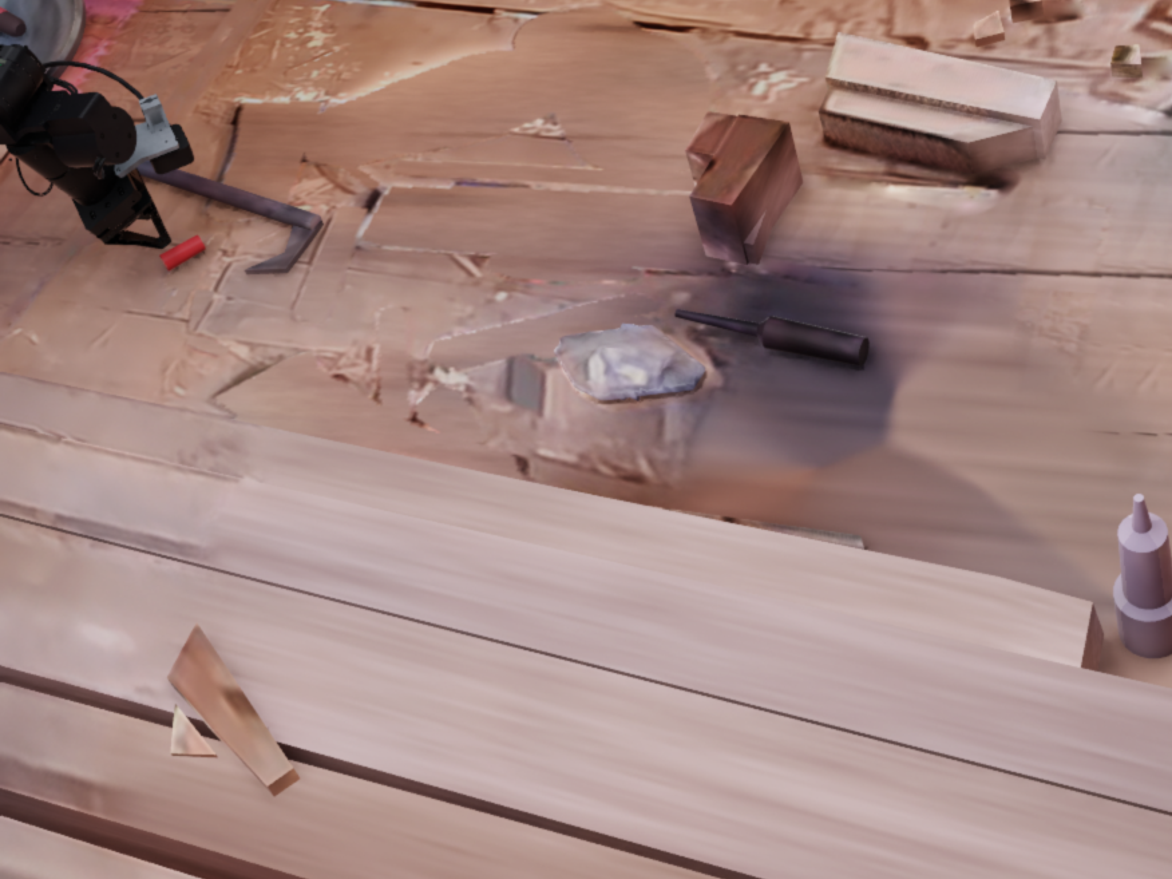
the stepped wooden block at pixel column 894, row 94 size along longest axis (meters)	0.24
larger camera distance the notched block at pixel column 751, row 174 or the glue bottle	notched block
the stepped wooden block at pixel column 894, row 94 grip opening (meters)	0.11
